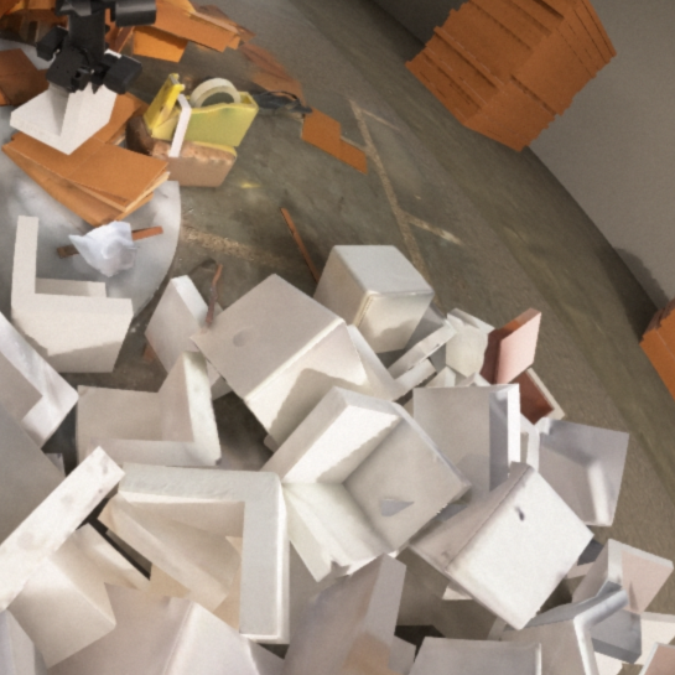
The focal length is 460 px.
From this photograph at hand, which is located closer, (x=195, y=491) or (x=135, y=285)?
(x=195, y=491)

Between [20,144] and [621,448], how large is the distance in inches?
47.38

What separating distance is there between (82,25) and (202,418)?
0.557m

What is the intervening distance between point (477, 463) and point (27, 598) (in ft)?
1.760

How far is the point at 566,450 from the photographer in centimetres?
64.9

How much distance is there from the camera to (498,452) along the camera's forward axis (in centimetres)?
49.4

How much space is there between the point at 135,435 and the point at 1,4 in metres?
1.160

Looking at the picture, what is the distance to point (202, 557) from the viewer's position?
42.9 centimetres

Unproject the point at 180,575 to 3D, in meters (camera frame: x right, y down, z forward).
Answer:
(-0.159, 0.243, 0.409)

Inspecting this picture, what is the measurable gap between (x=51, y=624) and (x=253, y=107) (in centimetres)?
100.1

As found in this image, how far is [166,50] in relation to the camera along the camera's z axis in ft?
4.076

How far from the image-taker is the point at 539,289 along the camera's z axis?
1.961 m

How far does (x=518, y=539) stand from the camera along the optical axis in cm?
46.2

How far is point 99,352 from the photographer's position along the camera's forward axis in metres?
0.582

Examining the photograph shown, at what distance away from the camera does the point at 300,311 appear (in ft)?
1.846

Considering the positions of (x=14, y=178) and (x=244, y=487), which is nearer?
(x=244, y=487)

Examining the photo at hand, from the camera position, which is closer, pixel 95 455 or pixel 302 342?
pixel 95 455

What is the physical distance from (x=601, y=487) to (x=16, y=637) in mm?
740

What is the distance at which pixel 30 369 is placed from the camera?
1.446 ft

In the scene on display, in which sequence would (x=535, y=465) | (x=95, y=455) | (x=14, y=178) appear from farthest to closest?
(x=14, y=178), (x=535, y=465), (x=95, y=455)

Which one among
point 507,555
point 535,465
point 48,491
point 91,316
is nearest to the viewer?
point 48,491

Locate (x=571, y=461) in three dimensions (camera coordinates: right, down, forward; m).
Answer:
(0.361, 0.200, 0.641)

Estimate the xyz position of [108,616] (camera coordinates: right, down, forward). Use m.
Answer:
(-0.204, 0.253, 0.329)
